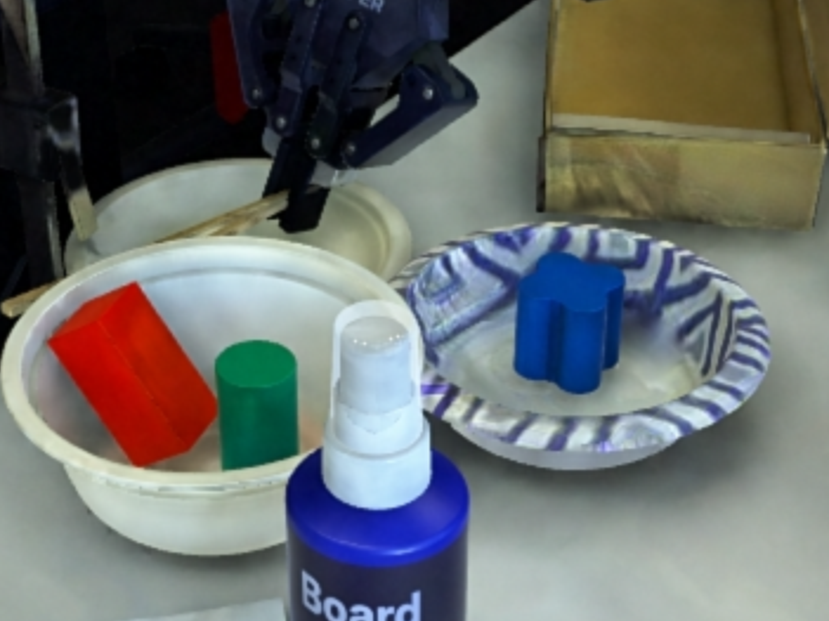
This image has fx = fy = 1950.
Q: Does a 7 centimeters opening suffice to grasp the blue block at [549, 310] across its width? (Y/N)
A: Y
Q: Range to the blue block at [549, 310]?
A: Depth: 75.9 centimeters.
